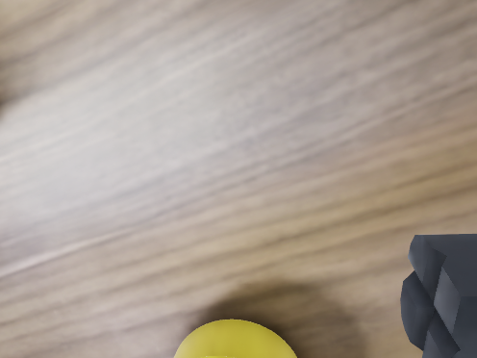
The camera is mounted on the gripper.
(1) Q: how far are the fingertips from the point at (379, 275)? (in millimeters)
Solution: 127
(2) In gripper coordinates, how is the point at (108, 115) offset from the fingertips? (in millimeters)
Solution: 14 left, 25 down and 112 forward
